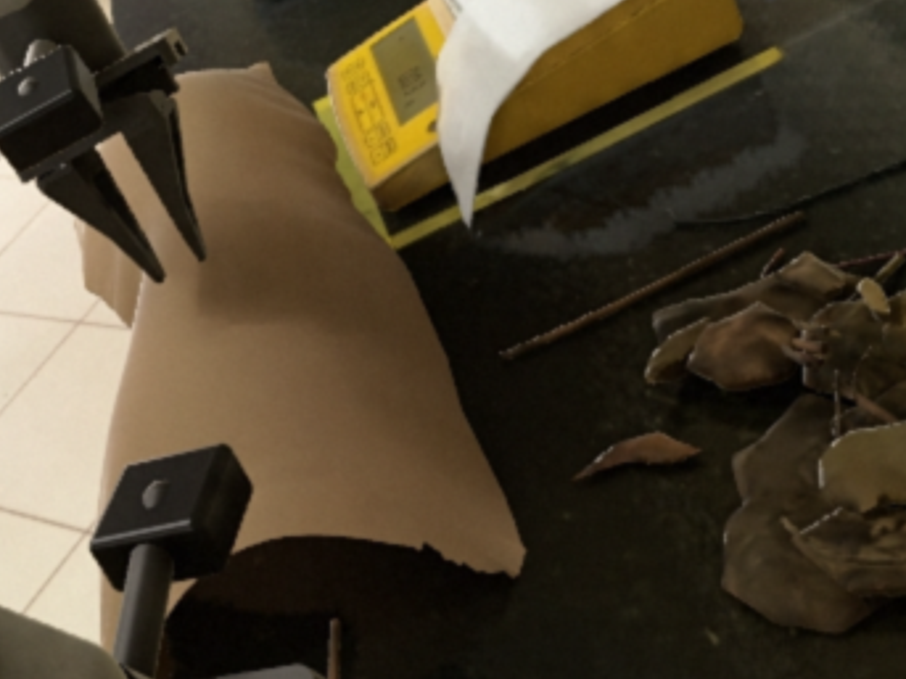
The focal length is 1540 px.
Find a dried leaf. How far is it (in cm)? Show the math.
Position in the image: (857, 331)
Opposite edges: (805, 383), (882, 332)
Apparent size = sqrt((882 - 805)**2 + (383 - 332)**2) = 92 px
Real size ~ 3.6 cm
Distance = focal length * real size / apparent size = 1540 * 3.6 / 92 = 60.3 cm
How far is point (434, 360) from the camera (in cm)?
74.2
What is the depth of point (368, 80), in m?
0.940
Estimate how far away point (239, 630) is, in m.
0.668
